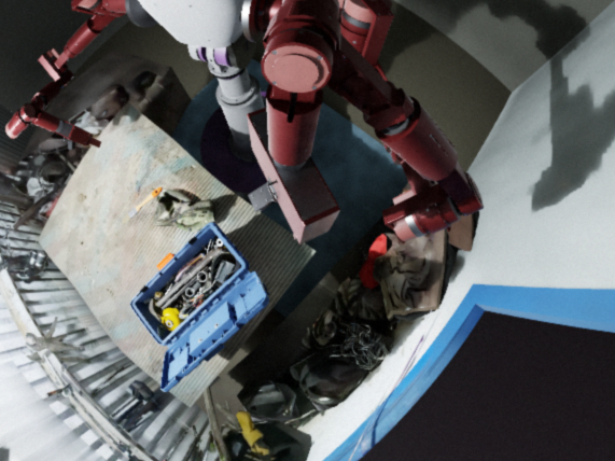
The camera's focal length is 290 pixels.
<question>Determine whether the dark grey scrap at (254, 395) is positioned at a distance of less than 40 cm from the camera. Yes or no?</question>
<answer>no</answer>
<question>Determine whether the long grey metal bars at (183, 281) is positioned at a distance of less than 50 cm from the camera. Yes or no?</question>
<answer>no</answer>
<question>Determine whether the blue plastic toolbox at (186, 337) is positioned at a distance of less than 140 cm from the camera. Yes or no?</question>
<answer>yes</answer>
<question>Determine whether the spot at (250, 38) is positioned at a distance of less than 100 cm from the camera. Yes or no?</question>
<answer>yes</answer>
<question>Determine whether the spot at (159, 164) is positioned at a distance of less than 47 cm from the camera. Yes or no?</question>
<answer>no</answer>
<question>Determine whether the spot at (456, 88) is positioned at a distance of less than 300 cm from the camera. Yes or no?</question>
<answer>yes</answer>
